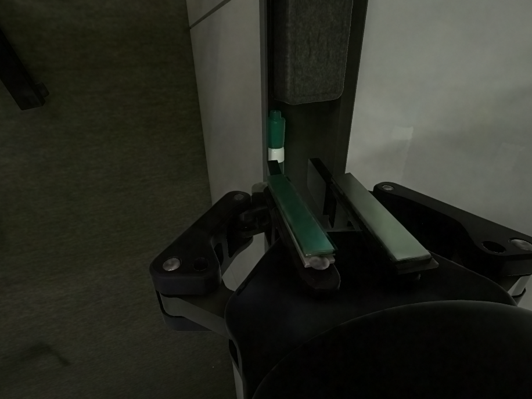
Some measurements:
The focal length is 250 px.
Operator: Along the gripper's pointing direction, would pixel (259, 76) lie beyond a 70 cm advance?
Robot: Nope.
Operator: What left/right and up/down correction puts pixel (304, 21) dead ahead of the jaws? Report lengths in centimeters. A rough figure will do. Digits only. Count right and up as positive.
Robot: (+1, +9)
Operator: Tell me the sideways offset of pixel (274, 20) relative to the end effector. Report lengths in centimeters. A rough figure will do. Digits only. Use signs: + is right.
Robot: -1
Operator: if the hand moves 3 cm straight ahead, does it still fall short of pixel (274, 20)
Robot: Yep.
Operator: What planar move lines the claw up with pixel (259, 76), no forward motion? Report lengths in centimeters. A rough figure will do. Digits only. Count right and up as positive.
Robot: (+0, +4)
